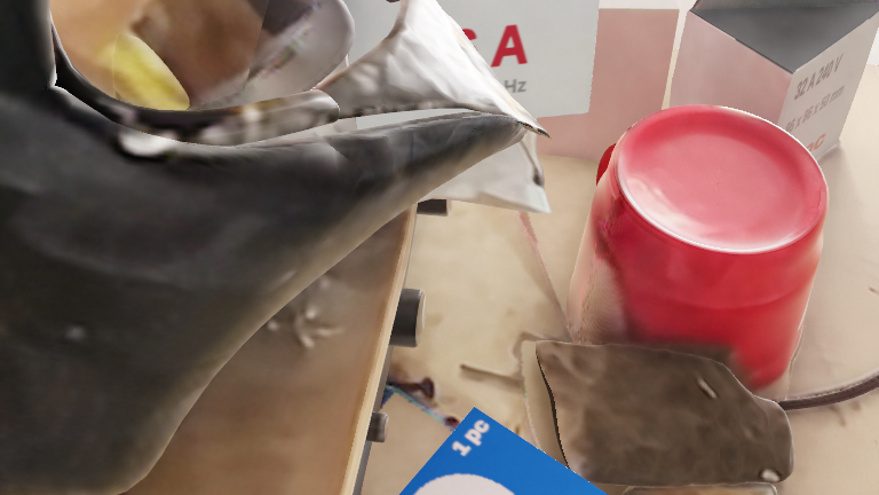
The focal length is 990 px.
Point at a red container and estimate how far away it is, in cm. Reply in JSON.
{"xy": [695, 249], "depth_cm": 31.8}
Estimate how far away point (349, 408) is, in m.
0.226
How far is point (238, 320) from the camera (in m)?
0.130
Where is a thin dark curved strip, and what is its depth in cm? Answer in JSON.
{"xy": [825, 399], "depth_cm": 36.9}
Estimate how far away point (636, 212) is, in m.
0.327
